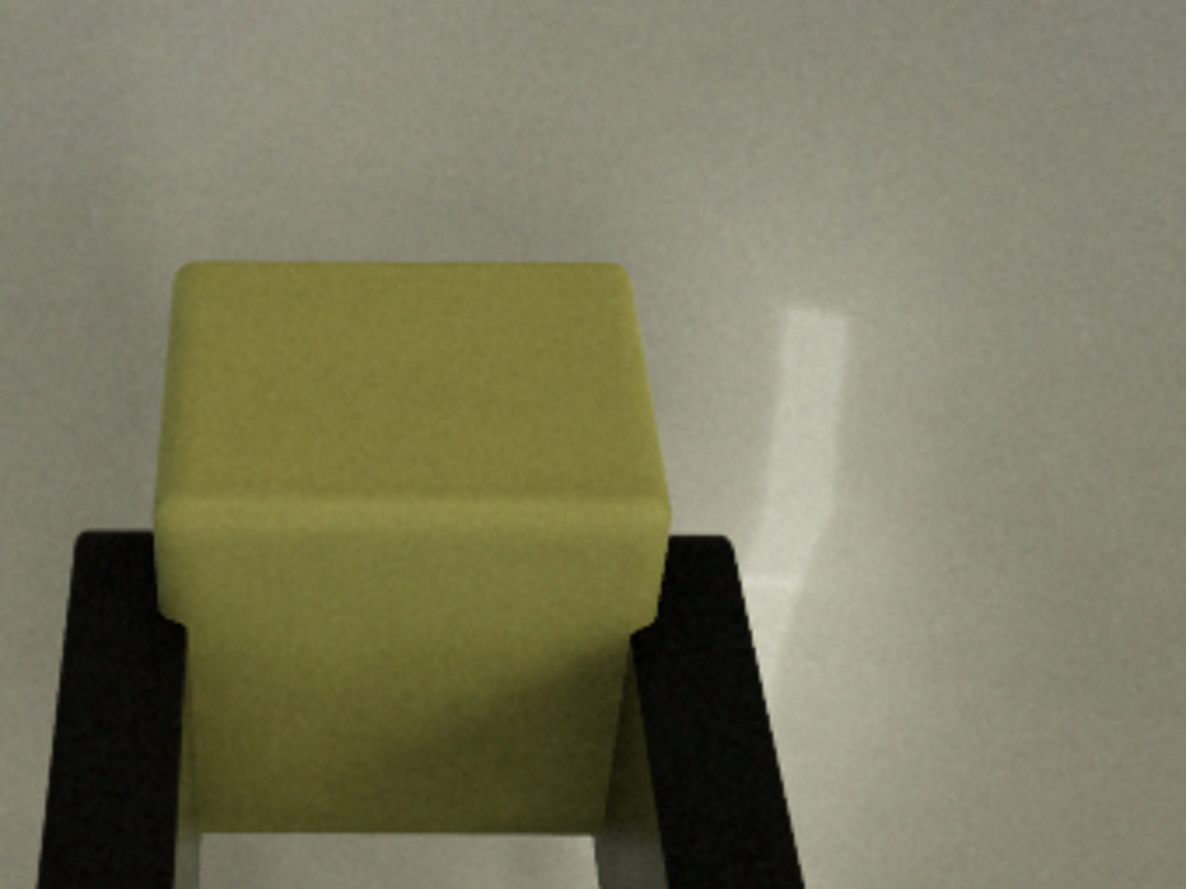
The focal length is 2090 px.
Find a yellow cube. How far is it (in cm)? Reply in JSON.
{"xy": [330, 575], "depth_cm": 11.1}
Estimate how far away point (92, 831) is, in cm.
10.3
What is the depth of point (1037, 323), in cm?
17.8
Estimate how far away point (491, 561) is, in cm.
11.0
